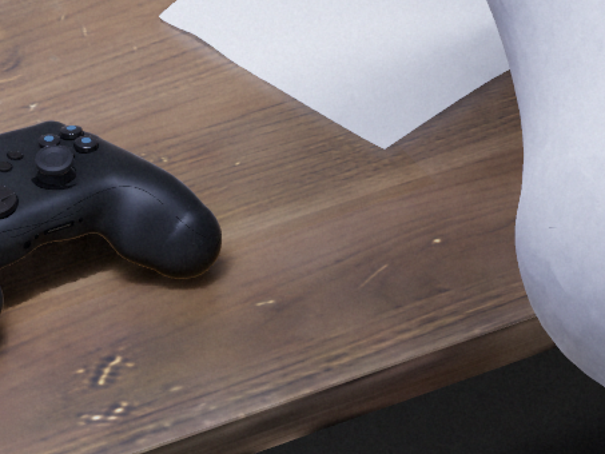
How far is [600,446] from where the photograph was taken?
306.8 centimetres

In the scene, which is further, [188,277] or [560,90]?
[188,277]

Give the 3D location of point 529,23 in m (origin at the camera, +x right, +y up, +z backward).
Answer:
(0.073, 0.066, -1.313)

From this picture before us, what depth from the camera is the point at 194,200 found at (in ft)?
5.930

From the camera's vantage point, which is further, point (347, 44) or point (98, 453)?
point (347, 44)

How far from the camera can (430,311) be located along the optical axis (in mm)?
1807

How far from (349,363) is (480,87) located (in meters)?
0.219

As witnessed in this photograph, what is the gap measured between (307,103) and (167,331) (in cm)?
18.2

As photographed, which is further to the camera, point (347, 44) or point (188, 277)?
point (347, 44)

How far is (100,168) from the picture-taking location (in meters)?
1.805

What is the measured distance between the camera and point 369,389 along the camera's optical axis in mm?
1778

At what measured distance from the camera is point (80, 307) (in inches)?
70.82

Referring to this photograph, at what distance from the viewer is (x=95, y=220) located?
179.8 centimetres

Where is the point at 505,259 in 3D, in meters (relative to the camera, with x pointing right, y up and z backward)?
(0.092, -0.015, -1.839)

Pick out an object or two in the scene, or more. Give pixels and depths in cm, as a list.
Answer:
- white square sheet (283, 16): 197.8 cm

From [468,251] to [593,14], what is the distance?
1.826ft

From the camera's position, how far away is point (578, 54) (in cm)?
129.2

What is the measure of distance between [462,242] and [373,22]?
17.4 cm
